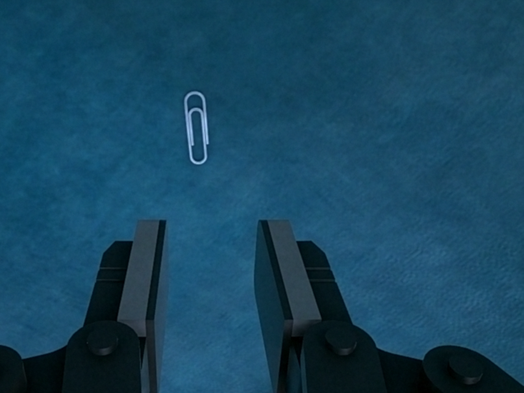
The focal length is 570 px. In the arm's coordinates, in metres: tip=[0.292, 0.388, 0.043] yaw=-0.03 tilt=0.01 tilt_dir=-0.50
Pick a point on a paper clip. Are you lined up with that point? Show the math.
Paper clip: pixel (204, 127)
Where the gripper would land: (202, 129)
Error right in the image ≈ 0.001 m
Error up in the image ≈ 0.001 m
Image right, in the arm's axes = (cos(yaw), sin(yaw)) = (cos(-0.03), sin(-0.03)) = (1.000, -0.030)
Image up, in the arm's axes = (-sin(yaw), cos(yaw)) = (0.030, 1.000)
Move = error right * image right + error up * image up = 0.001 * (1.000, -0.030) + 0.001 * (0.030, 1.000) = (0.001, 0.001) m
Goal = tip + move = (0.292, 0.388) + (0.001, 0.001) = (0.293, 0.389) m
Distance to move = sqrt(0.001^2 + 0.001^2) = 0.001 m
Lined up (within 0.02 m)? 0.001 < 0.02, so yes
